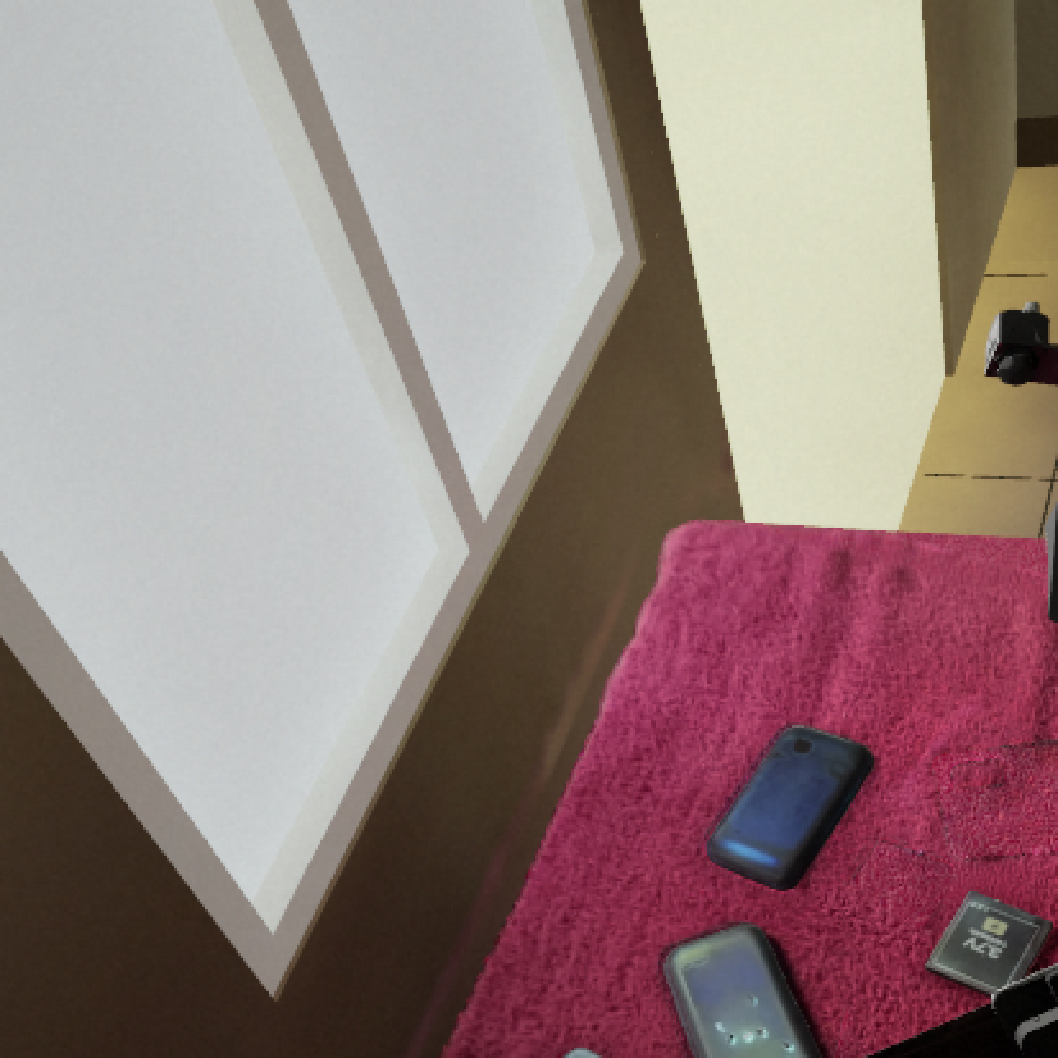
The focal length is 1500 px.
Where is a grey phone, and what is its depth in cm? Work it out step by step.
Position in the image: (718, 967)
Endpoints: (691, 1051), (799, 1010)
Apparent size = √((799 − 691)² + (1051 − 1010)²) = 116 px
Physical size ≈ 6.1 cm
Depth = focal length × physical size / apparent size = 1500 × 6.1 / 116 = 78.9 cm
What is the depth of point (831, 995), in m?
0.80
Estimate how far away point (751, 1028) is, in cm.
79.3
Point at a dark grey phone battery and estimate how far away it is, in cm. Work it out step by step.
Position in the image: (987, 941)
Endpoints: (948, 925), (1031, 967)
Apparent size = √((1031 − 948)² + (967 − 925)²) = 93 px
Physical size ≈ 4.7 cm
Depth = focal length × physical size / apparent size = 1500 × 4.7 / 93 = 75.8 cm
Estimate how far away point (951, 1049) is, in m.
0.63
